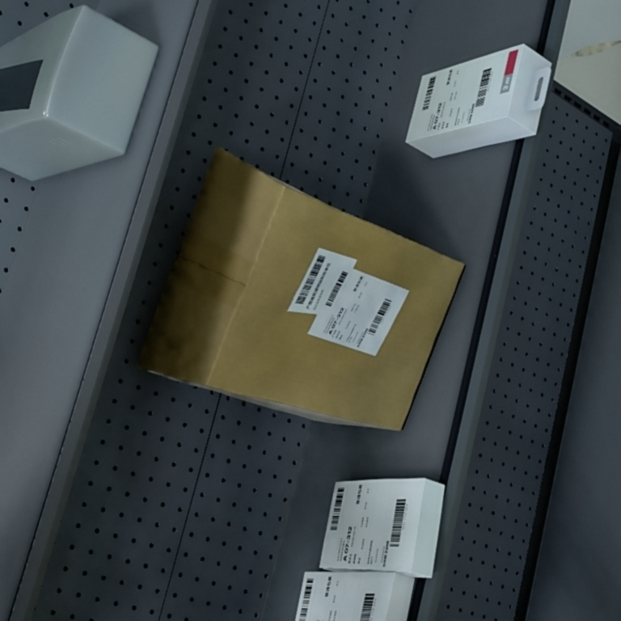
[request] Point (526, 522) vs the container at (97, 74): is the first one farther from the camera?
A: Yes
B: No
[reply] A
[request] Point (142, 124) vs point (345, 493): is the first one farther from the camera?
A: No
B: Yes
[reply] A
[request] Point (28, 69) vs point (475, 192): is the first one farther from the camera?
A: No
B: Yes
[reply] A
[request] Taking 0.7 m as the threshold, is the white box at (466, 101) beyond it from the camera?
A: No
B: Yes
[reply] B
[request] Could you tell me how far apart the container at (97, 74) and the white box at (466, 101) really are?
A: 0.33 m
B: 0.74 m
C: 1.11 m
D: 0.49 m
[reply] D
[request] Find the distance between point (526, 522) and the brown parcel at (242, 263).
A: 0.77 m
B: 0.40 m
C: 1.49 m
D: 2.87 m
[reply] A
